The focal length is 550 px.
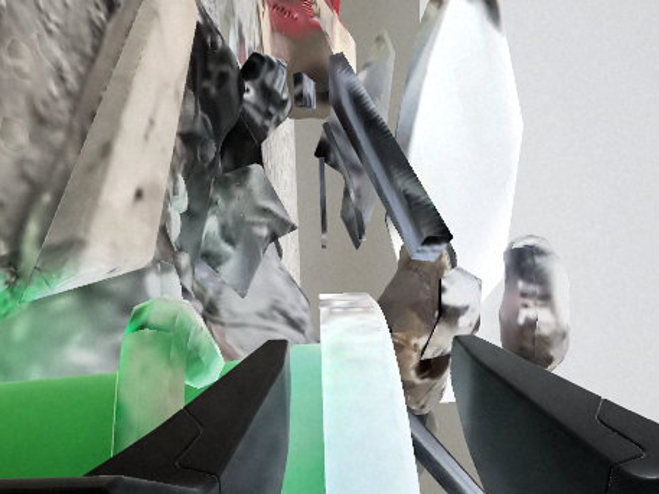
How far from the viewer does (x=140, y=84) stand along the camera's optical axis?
1.511 ft

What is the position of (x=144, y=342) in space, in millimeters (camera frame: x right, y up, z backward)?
(-36, -19, -108)

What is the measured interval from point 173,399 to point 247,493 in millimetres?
42

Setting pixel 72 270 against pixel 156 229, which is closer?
pixel 72 270

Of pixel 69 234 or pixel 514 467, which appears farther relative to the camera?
pixel 69 234

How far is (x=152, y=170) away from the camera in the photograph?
1.438 feet

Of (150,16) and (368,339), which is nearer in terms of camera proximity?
(368,339)

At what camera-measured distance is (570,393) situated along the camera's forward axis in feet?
0.255

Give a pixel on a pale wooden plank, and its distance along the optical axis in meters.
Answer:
[123,147], 0.416 meters

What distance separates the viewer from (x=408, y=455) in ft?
0.378

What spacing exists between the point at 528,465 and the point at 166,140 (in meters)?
0.442

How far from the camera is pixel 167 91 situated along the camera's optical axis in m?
0.493

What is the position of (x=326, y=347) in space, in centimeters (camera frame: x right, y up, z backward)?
(-0.1, -2.6, -14.1)

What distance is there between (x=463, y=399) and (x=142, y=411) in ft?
0.197

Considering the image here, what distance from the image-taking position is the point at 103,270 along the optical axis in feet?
1.198

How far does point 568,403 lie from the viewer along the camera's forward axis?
0.074 m

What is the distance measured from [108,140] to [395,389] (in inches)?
13.73

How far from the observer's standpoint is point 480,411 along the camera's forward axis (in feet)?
0.303
